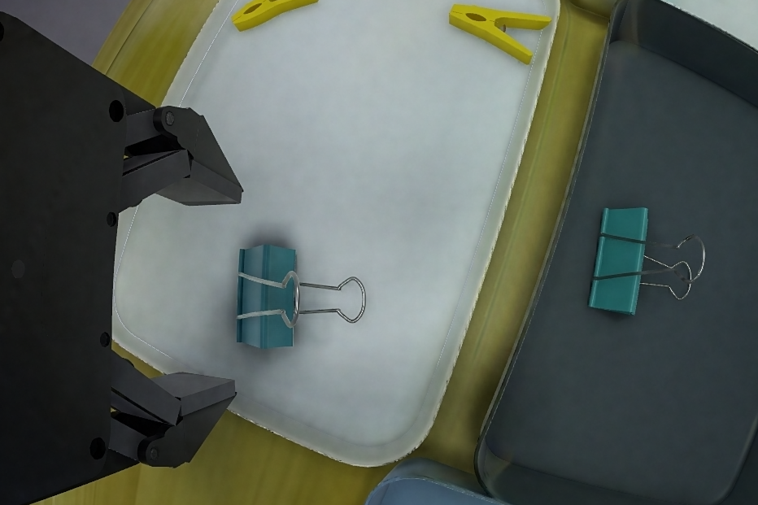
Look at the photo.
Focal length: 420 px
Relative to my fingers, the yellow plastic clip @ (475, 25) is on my right.
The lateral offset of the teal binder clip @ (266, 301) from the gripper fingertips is 8 mm to the right.
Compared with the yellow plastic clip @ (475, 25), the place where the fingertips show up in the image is lower.
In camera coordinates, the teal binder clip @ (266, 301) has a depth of 189 mm.
